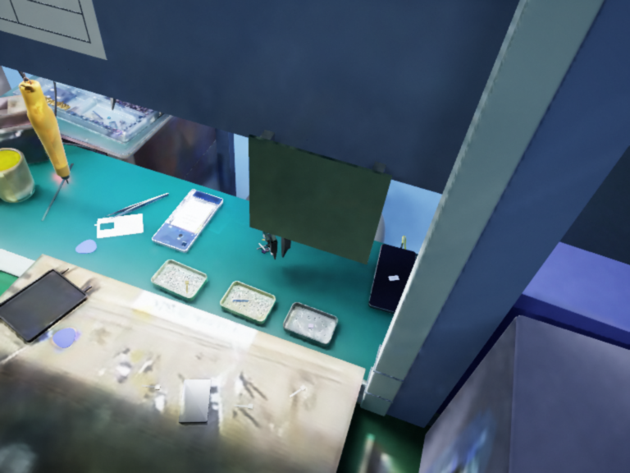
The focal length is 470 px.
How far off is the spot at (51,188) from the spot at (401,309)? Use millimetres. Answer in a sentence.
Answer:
Measured point to point, the spot at (401,309) and the spot at (51,188) are 849 mm apart.
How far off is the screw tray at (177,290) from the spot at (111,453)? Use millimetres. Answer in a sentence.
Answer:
Measured point to point, the spot at (111,453) and the screw tray at (177,290) are 305 mm apart.
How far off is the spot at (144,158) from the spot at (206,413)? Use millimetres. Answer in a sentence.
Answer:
Measured point to point, the spot at (206,413) and the spot at (144,158) are 913 mm apart.
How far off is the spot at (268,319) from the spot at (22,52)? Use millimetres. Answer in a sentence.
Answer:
Measured point to point, the spot at (22,52) and the spot at (268,319) are 543 mm apart.
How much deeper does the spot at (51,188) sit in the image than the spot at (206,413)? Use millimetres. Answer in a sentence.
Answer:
Measured from the camera, the spot at (51,188) sits behind the spot at (206,413) by 335 mm.
